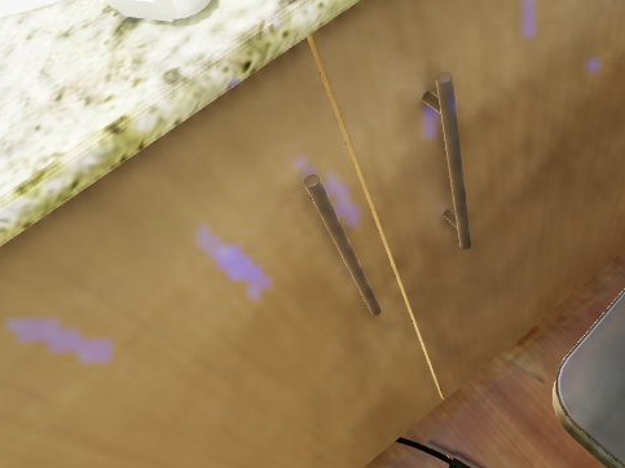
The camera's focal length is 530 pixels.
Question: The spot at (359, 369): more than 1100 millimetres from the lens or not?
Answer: no

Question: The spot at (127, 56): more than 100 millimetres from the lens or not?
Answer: yes

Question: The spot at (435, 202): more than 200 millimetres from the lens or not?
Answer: yes

